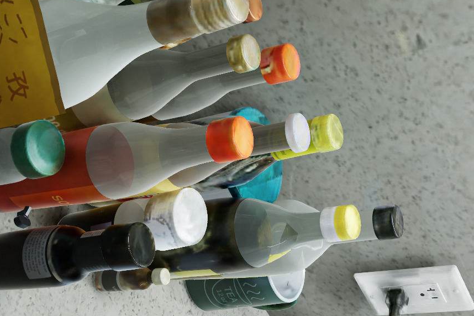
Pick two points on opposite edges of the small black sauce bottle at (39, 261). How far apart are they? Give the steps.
Actual size ≈ 4.7 cm
Opposite edges: (35, 228), (43, 288)
Apparent size = √((43 - 35)² + (288 - 228)²) = 61 px
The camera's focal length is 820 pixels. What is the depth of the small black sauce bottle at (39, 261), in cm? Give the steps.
Distance = focal length · actual size / apparent size = 820 · 4.7 / 61 = 63.2 cm
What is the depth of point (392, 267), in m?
0.917
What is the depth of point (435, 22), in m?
0.697
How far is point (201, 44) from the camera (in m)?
0.798
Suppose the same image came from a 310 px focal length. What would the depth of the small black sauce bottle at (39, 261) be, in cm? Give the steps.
Distance = focal length · actual size / apparent size = 310 · 4.7 / 61 = 23.9 cm
